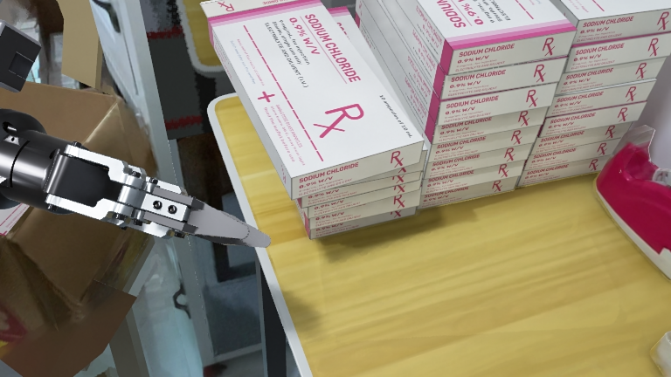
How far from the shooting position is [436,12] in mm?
497

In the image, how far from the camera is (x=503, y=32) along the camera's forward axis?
483 mm

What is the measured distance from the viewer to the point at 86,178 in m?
0.375

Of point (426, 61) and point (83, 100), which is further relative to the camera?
point (83, 100)

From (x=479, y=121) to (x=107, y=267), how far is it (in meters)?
0.551

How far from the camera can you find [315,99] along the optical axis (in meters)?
0.497

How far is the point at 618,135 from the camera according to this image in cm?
62.1

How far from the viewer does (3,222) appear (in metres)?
0.859

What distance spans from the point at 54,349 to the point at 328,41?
0.506 m

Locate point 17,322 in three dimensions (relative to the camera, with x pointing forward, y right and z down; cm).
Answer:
(68.9, -34.5, 14.6)

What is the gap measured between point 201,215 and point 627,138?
42.0 cm

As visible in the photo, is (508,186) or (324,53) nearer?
(324,53)

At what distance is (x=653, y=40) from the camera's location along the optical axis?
0.537 m

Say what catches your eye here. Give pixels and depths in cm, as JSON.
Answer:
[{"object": "stacked medication box", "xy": [379, 40], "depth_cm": 61.2}]

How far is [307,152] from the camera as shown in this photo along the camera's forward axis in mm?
458

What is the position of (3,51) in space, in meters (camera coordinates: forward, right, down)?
(0.441, -0.231, -0.095)

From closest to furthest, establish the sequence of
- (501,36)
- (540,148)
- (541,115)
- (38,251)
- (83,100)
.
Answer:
1. (501,36)
2. (541,115)
3. (540,148)
4. (38,251)
5. (83,100)

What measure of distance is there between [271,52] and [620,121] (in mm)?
334
